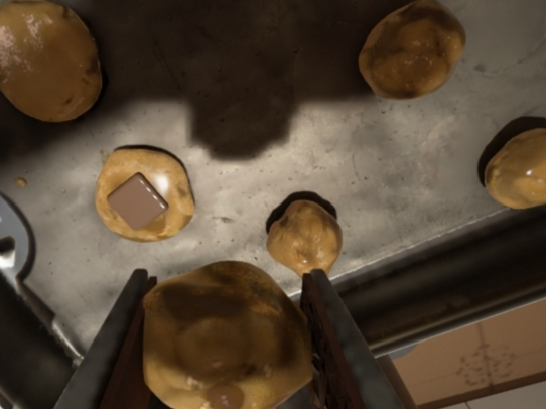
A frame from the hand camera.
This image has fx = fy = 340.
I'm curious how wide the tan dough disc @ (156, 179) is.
Just about 2.3 inches.
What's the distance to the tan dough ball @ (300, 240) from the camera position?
7.3 inches from the camera.
